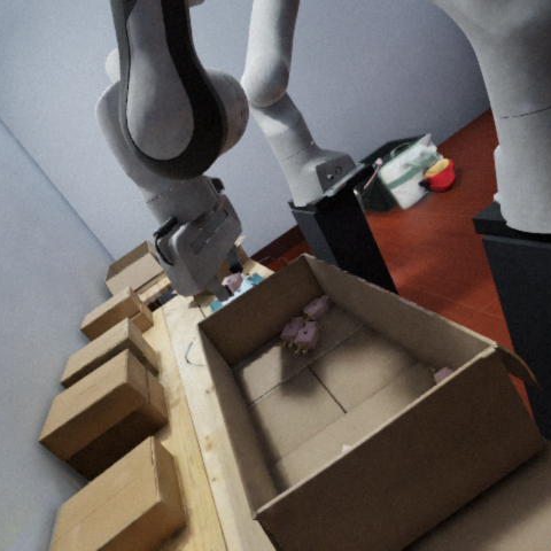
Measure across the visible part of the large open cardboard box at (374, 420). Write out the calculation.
Real span ~ 33.9 cm
Endpoints: (275, 271), (441, 520)
Span in the image = sqrt((441 - 275)**2 + (520 - 271)**2) = 299 px
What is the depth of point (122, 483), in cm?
38.1
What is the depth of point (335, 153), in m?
0.913
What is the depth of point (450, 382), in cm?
22.5
